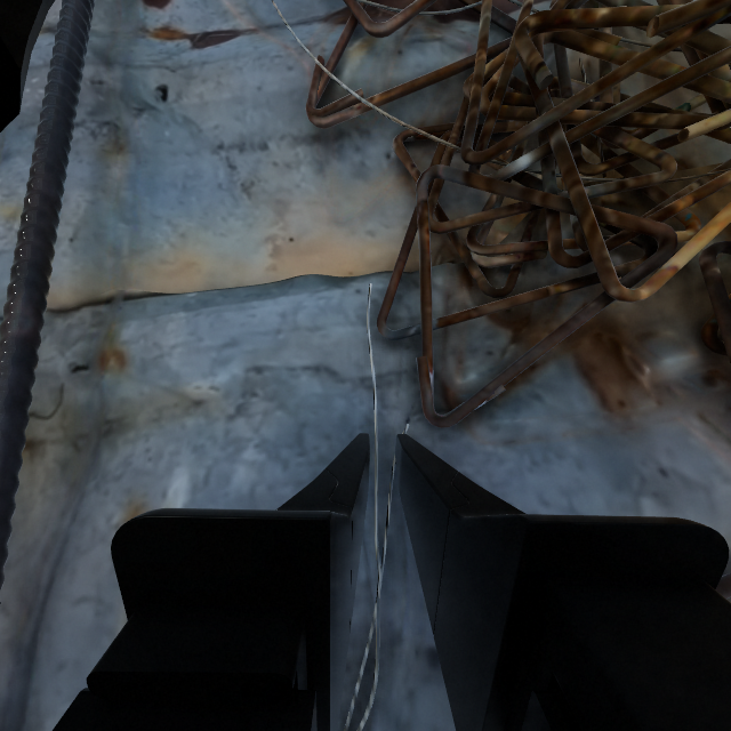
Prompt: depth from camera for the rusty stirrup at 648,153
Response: 5.1 inches

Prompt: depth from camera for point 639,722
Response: 1.0 inches

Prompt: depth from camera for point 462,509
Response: 2.3 inches

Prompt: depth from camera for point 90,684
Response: 1.3 inches

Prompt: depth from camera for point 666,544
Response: 1.4 inches

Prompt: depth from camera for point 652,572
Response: 1.5 inches

